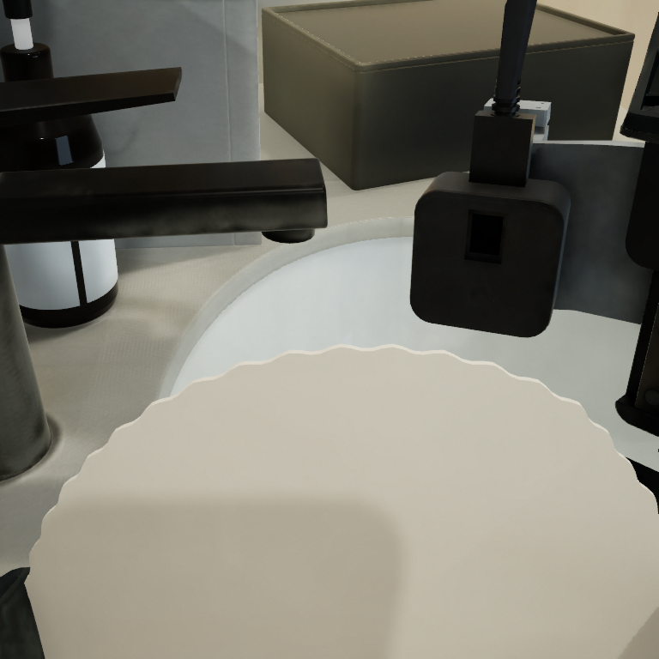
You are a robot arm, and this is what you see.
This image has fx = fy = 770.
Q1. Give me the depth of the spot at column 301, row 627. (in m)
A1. Roughly 0.091 m

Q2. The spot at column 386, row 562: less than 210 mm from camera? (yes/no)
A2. Yes

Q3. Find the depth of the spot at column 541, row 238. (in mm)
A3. Roughly 211 mm

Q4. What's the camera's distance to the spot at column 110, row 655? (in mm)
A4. Roughly 93 mm

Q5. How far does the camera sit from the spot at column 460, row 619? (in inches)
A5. Roughly 3.6 in

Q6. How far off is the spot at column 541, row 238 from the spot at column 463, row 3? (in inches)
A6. Roughly 23.3 in

